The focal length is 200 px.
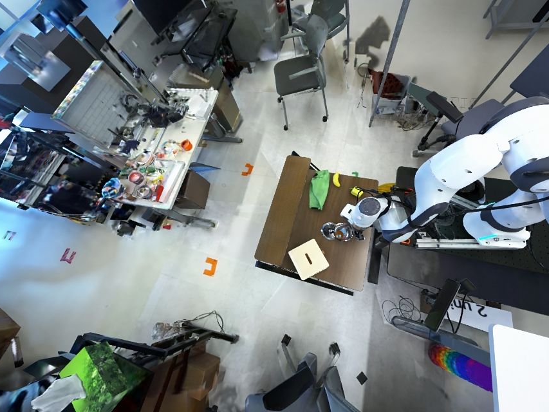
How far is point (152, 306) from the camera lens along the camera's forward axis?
6.155 ft

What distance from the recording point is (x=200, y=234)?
6.734 feet

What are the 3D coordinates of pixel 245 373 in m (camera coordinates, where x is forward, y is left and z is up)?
(1.525, 0.226, -1.275)

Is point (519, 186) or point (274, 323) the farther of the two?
point (274, 323)

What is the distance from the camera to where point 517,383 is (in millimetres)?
557

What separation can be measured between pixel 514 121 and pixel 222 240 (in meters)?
1.95

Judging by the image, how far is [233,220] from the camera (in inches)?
80.06

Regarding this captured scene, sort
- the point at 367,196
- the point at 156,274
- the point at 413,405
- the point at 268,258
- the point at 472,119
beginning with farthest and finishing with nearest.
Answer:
1. the point at 156,274
2. the point at 472,119
3. the point at 413,405
4. the point at 367,196
5. the point at 268,258

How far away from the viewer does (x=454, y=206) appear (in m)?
0.95

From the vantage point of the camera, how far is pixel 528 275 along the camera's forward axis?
806mm

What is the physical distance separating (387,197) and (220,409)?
1.89 meters

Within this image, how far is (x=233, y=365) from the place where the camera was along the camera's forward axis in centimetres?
156.2

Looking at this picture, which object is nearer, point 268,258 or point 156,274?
point 268,258

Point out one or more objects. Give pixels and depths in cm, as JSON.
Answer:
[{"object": "green cloth", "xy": [318, 197], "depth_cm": 116.4}, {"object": "wooden box", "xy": [311, 253], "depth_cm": 96.9}]

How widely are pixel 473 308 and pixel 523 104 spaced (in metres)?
1.41

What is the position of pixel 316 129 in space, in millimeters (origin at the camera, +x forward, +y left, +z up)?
(2248, -469, 872)

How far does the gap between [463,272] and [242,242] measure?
156.9 centimetres

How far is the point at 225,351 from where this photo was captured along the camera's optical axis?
5.275 ft
